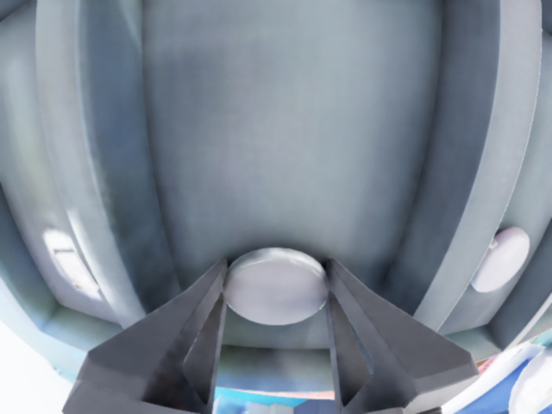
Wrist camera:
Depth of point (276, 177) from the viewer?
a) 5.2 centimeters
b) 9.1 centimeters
b
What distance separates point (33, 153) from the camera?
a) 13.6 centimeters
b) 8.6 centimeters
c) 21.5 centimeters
b
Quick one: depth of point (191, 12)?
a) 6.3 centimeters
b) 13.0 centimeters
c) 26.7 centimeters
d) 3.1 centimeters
a
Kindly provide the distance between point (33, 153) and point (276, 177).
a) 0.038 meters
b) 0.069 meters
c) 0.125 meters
c
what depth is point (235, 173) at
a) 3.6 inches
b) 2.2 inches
a
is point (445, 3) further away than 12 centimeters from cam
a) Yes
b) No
b
